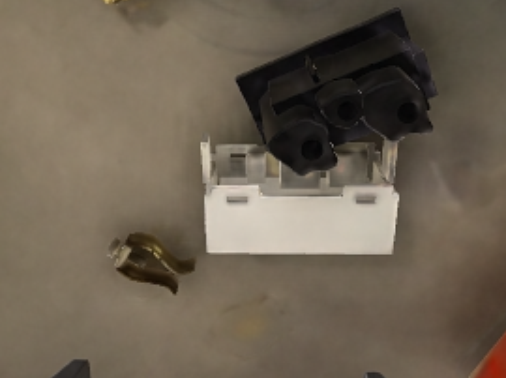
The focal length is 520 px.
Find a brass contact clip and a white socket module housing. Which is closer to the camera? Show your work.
Brass contact clip: at (122, 261), depth: about 13.7 cm
White socket module housing: at (319, 218), depth: about 11.6 cm
Depths: 11.6 < 13.7
Closer: white socket module housing
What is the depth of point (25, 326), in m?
0.154
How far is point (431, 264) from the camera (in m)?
0.143
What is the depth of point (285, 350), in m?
0.156
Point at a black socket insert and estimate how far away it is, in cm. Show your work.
Position in the image: (386, 85)
Opposite edges: (260, 134), (428, 63)
Size in the image = sqrt((428 - 260)^2 + (134 - 63)^2) = 182 px
Physical size: about 3.7 cm
Depth = focal length * physical size / size in the image = 520 * 3.7 / 182 = 10.6 cm
